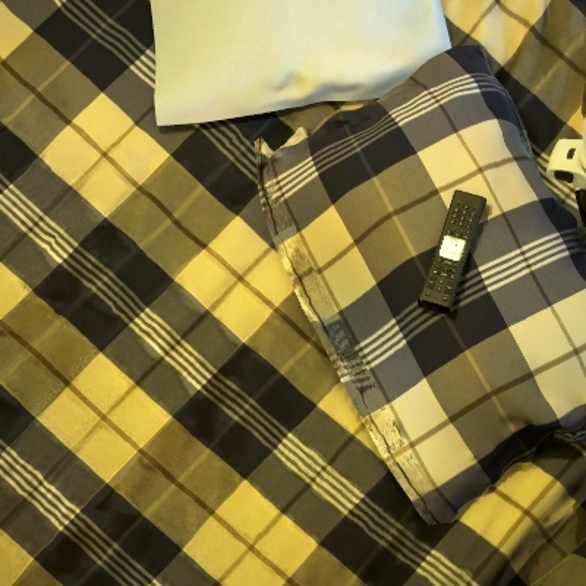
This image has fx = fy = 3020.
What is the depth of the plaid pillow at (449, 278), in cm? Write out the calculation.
Physical size ≈ 59.9 cm
Endpoints: (360, 108), (537, 445)
Size in the image = √((537 - 360)² + (445 - 108)²) = 381 px
Depth = focal length × physical size / size in the image = 3020 × 59.9 / 381 = 474.8 cm
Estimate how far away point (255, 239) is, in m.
4.710
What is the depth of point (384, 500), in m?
4.537
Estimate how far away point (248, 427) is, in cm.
458.8
